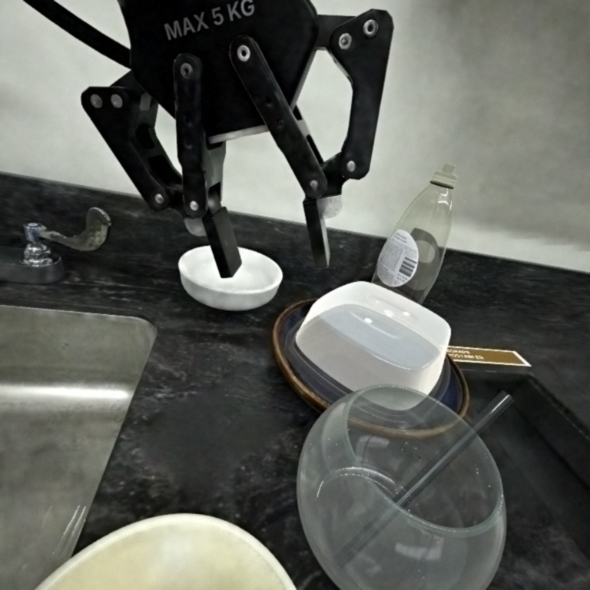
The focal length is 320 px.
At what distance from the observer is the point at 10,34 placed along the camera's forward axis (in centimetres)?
33.8

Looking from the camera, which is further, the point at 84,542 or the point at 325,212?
the point at 84,542

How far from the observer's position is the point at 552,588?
221 millimetres

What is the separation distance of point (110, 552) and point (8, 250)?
1.431ft

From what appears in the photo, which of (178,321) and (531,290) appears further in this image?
(531,290)

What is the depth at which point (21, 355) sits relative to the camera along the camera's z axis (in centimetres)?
39.3

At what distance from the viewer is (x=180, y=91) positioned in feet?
0.44

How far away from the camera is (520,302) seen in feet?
2.07

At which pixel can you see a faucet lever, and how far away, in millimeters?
(98, 236), 359 millimeters

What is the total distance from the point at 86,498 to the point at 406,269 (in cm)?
47.3

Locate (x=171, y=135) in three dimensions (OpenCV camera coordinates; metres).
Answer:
(-0.159, -0.206, 0.407)

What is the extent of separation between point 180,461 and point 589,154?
705 millimetres

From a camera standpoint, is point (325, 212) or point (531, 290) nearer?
point (325, 212)

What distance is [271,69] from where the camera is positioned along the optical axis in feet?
0.43

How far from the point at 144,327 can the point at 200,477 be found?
214mm

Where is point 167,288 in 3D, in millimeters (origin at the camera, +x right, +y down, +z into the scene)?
(-178, -9, 439)

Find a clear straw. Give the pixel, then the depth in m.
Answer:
[467, 432], 0.188 m

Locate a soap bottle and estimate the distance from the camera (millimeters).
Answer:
[398,265], 467 millimeters

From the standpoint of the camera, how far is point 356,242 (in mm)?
510

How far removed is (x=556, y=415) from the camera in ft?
1.36
